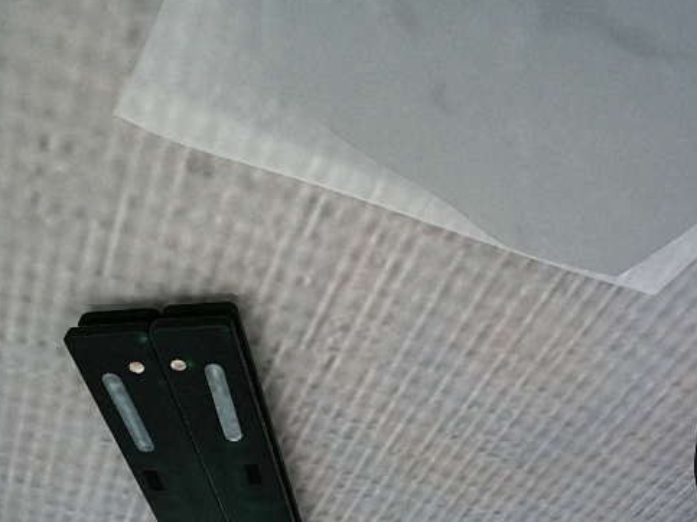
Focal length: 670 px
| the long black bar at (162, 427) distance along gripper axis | 16.5 cm. |
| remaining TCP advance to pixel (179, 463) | 17.4 cm. |
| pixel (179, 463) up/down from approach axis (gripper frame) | Down by 11.8 cm. |
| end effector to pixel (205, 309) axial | 15.6 cm. |
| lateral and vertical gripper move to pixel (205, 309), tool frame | Left by 5.3 cm, down by 4.3 cm. |
